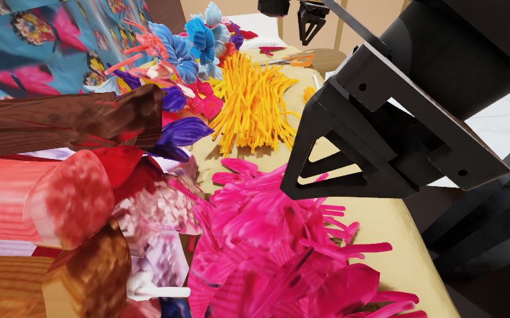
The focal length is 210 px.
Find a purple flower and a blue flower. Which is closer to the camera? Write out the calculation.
Purple flower: pixel (170, 136), depth ≈ 25.5 cm
Blue flower: pixel (199, 48), depth ≈ 42.6 cm
Comparison: 25.5 < 42.6
Closer to the camera: purple flower
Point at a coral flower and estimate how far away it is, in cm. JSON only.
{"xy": [150, 41], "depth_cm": 30.2}
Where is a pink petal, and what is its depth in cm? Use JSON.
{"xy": [234, 163], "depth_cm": 36.9}
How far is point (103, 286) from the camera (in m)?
0.131
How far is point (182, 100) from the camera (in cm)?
26.6
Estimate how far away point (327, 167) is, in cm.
16.5
